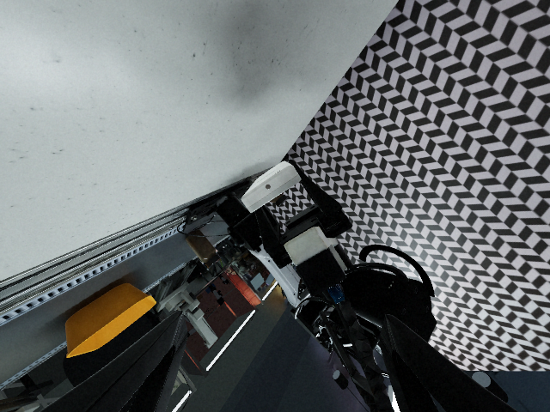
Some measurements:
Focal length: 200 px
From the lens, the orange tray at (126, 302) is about 43.7 centimeters away.
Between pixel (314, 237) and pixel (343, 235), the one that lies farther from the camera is pixel (343, 235).
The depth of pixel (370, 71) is 48.9 centimeters.
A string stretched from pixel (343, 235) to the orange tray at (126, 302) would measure 64.9 centimeters.
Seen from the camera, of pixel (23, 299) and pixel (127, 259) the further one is pixel (127, 259).
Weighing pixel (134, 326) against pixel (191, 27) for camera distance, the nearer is pixel (191, 27).
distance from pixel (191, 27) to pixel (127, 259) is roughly 43.1 centimeters
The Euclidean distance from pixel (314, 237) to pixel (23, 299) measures 40.9 centimeters.
